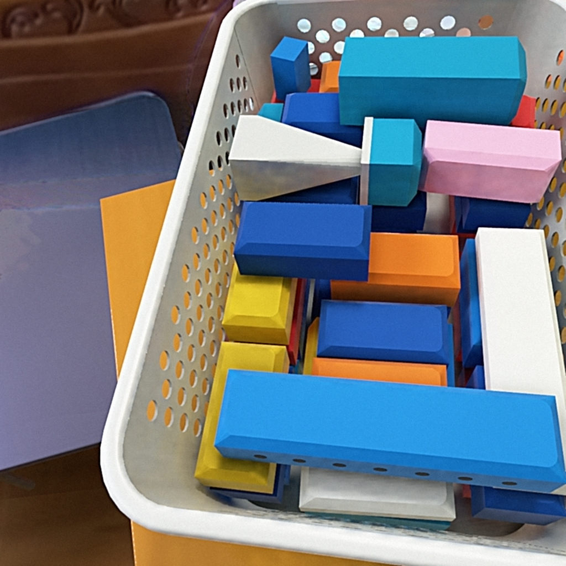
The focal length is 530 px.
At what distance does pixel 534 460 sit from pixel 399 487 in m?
0.06

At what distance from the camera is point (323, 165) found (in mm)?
278

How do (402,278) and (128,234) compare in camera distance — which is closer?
(402,278)

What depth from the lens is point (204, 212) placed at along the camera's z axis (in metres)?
0.27

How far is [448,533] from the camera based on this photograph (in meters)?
0.24

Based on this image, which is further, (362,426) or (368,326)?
(368,326)

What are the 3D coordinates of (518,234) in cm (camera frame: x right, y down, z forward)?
(11.9, -2.5, 26.8)

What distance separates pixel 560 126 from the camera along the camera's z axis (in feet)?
0.94

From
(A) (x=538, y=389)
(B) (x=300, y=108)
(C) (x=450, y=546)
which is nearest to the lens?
(C) (x=450, y=546)

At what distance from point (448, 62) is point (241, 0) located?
1.465 feet

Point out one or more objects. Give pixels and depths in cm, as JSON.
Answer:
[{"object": "yellow toy block", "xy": [251, 300], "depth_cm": 26.5}, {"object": "long blue brick", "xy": [454, 451], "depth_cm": 19.4}, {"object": "dark blue brick", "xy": [335, 230], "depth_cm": 25.2}, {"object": "pink toy block", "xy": [507, 167], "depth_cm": 25.9}]

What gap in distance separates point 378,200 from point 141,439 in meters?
0.17

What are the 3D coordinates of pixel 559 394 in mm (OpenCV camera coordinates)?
(117, 47, 225)

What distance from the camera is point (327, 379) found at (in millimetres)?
216

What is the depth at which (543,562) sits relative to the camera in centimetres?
15.9

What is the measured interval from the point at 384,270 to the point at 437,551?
0.444 feet

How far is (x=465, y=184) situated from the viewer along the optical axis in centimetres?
27.4

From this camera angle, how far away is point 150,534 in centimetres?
28.1
